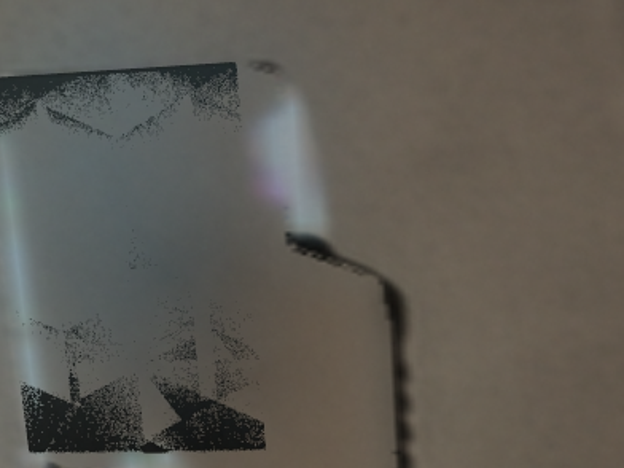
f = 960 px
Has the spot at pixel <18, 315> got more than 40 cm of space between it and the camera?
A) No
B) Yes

A)

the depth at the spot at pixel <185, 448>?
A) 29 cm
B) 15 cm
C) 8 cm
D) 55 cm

A)

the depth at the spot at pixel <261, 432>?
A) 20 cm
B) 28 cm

B)

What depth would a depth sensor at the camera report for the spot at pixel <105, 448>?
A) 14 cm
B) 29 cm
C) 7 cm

B)

